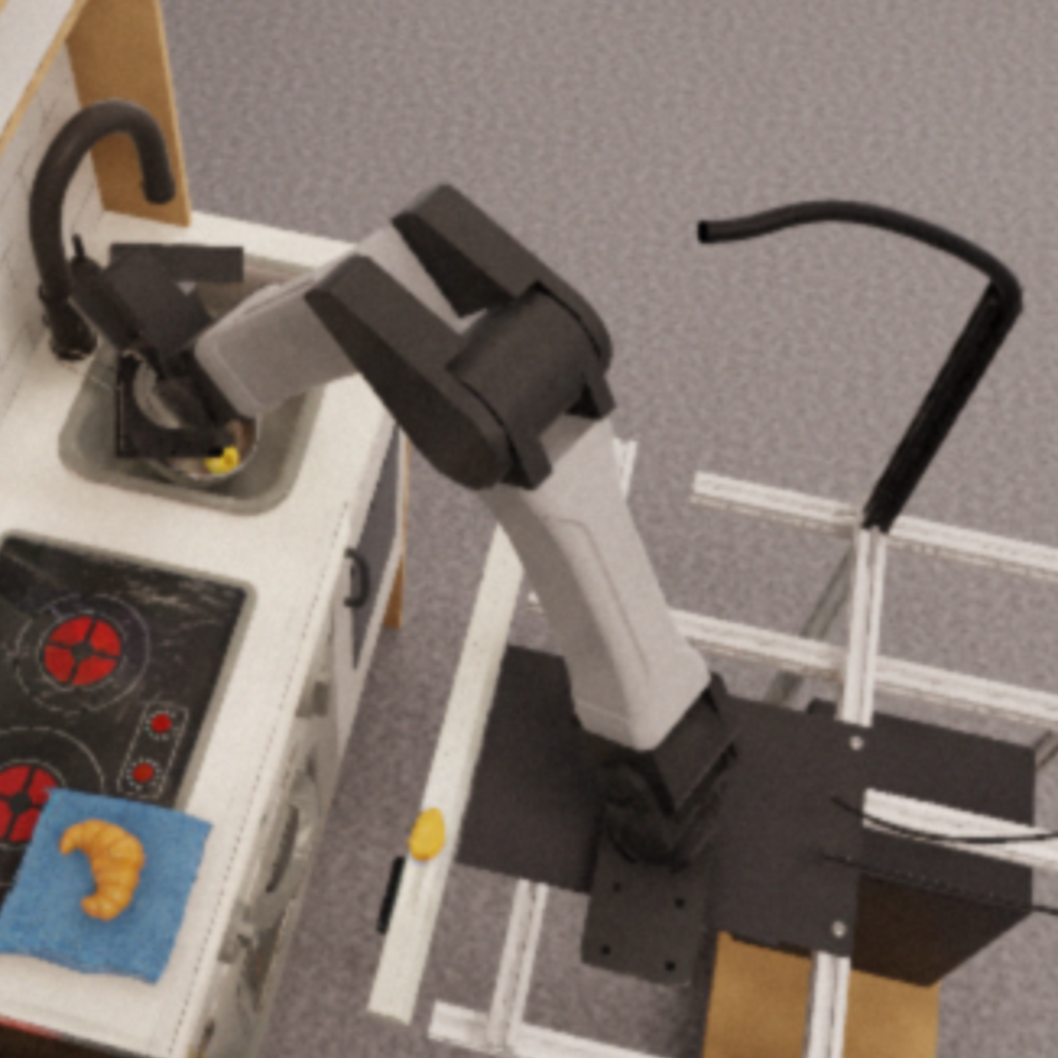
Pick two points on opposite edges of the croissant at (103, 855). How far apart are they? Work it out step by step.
Actual size ≈ 5.9 cm
Endpoints: (90, 821), (124, 908)
Apparent size = √((124 − 90)² + (908 − 821)²) = 93 px
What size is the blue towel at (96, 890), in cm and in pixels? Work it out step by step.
Actual size ≈ 10.9 cm
Endpoints: (73, 969), (125, 798)
Apparent size = √((125 − 73)² + (969 − 798)²) = 179 px
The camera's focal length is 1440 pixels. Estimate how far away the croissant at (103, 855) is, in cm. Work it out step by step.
Distance from the camera = focal length × actual size ÷ apparent size = 1440 × 5.9 ÷ 93 = 91.4 cm
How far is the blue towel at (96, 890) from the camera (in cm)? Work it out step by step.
Distance from the camera = focal length × actual size ÷ apparent size = 1440 × 10.9 ÷ 179 = 87.7 cm
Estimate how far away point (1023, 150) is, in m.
2.19
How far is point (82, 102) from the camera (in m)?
1.11
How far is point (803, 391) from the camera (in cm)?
194.1
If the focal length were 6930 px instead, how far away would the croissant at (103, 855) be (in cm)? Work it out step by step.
Distance from the camera = focal length × actual size ÷ apparent size = 6930 × 5.9 ÷ 93 = 439.6 cm
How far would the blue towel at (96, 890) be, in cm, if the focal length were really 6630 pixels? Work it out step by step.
Distance from the camera = focal length × actual size ÷ apparent size = 6630 × 10.9 ÷ 179 = 403.7 cm
